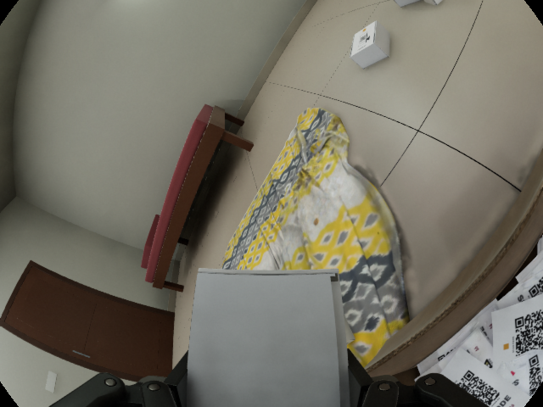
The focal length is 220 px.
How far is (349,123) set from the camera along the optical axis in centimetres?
66.3

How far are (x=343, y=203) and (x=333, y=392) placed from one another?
53.5 cm

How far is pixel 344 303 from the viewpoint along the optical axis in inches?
17.89

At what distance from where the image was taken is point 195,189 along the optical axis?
1637 mm

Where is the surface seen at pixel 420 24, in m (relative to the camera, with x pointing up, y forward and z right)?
(0.578, 0.438, 0.479)

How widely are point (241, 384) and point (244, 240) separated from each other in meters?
1.040

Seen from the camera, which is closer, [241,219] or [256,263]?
[256,263]

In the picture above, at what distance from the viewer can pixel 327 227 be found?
59.8 centimetres

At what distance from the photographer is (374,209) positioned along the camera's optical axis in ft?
1.537

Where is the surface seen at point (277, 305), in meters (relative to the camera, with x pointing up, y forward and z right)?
(-0.048, 0.098, 0.003)

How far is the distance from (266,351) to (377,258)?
40.9 centimetres

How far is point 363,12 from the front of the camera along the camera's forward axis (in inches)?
30.30

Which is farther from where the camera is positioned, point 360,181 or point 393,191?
point 360,181

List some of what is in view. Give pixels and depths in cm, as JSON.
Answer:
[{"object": "box", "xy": [371, 52], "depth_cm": 56.9}, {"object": "qr code card", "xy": [496, 318], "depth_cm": 15.0}]

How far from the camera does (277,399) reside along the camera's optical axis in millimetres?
70

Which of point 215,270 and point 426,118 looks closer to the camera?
point 215,270

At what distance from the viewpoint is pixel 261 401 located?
0.069 meters

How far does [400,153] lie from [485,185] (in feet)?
0.737
